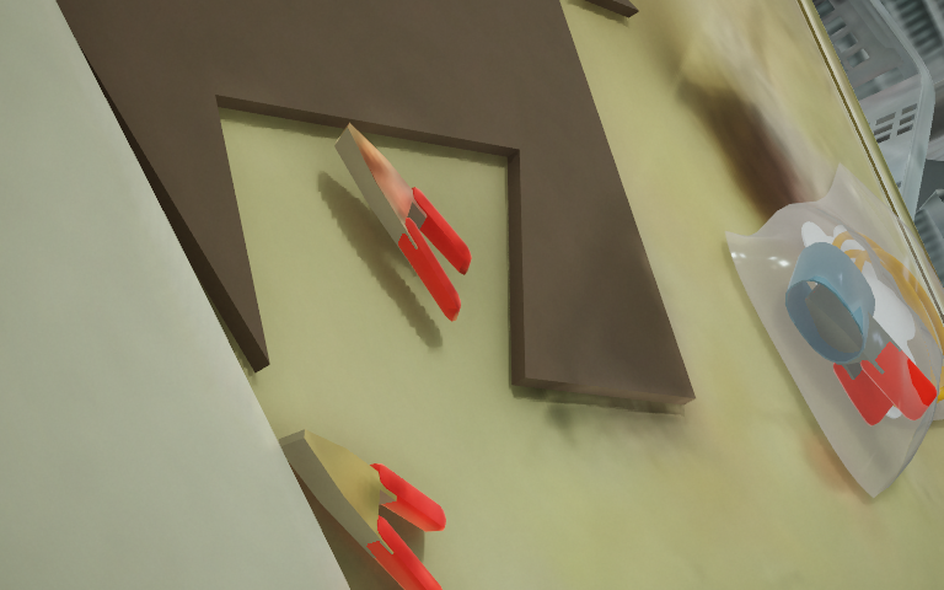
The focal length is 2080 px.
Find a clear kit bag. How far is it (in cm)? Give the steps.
Location: (837, 299)
Endpoints: (795, 203), (925, 434)
Size in pixels = √((925 − 795)² + (434 − 203)²) = 265 px
Actual size ≈ 5.9 cm
Distance = focal length × actual size / size in pixels = 2080 × 5.9 / 265 = 46.3 cm
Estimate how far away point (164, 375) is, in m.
0.257
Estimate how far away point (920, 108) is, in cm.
133.4
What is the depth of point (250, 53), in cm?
31.8
